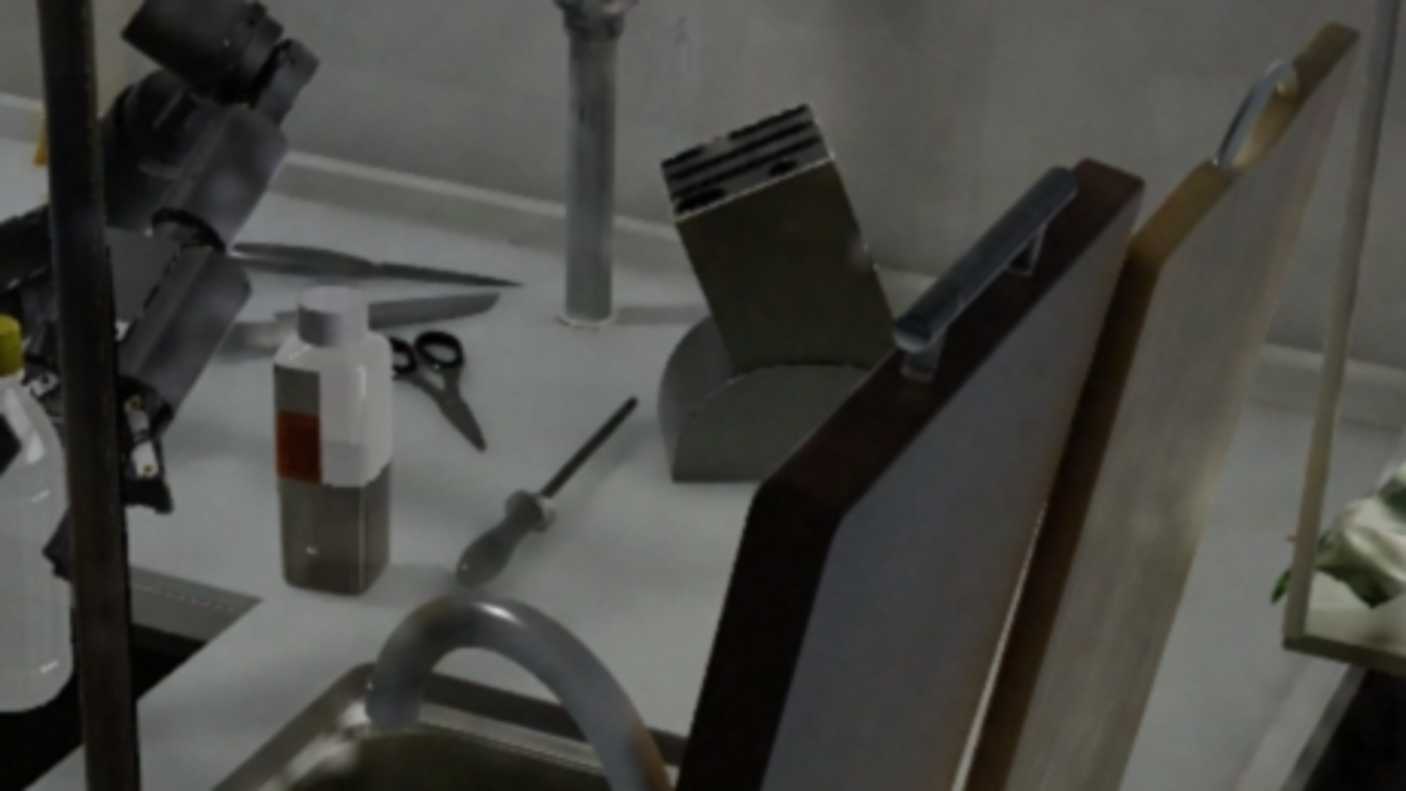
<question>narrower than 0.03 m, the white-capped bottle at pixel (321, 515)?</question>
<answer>No</answer>
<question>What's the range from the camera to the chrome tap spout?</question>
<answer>1.22 m</answer>
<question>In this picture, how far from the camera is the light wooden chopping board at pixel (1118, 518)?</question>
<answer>1.27 m</answer>
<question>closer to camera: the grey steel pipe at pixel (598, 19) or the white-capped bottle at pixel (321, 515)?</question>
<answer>The white-capped bottle</answer>
